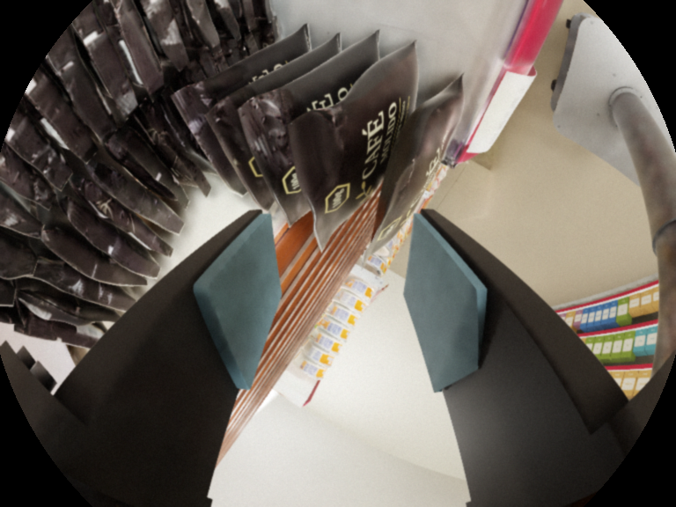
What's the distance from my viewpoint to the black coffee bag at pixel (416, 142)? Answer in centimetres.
8.9
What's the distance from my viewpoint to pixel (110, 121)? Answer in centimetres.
7.9
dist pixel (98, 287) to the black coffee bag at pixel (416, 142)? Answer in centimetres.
23.2
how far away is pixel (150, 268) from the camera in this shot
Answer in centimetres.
16.4
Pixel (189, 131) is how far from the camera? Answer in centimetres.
12.9
